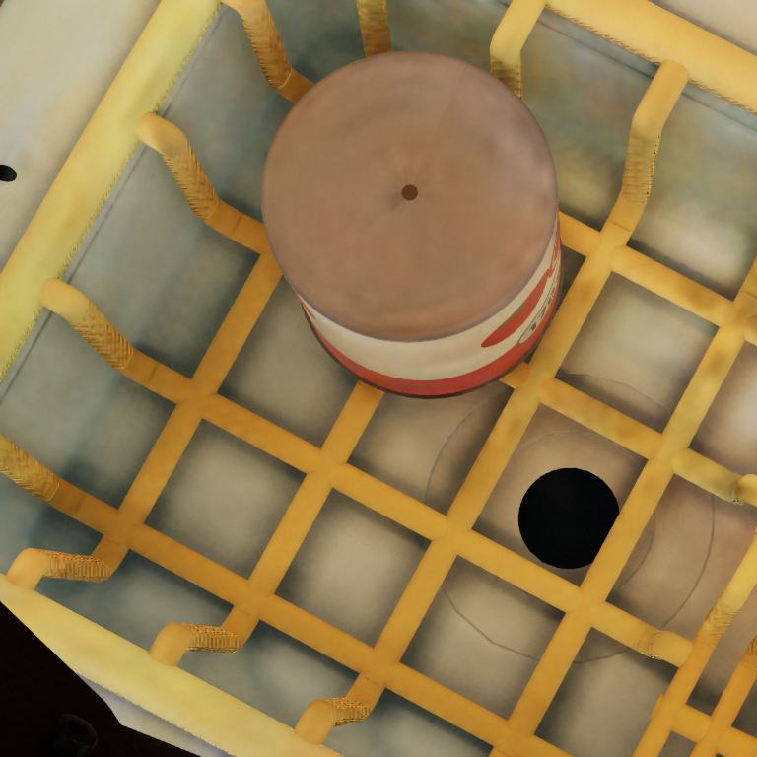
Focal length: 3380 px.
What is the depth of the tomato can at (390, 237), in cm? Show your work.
Actual size: about 4.4 cm
Endpoints: (292, 287), (552, 157)
Size in pixels = sqrt((552 - 292)^2 + (287 - 157)^2) = 291 px
Depth = focal length * actual size / size in pixels = 3380 * 4.4 / 291 = 51.1 cm
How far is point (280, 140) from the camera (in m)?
0.518
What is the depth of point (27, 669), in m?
0.364
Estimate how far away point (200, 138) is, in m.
0.559
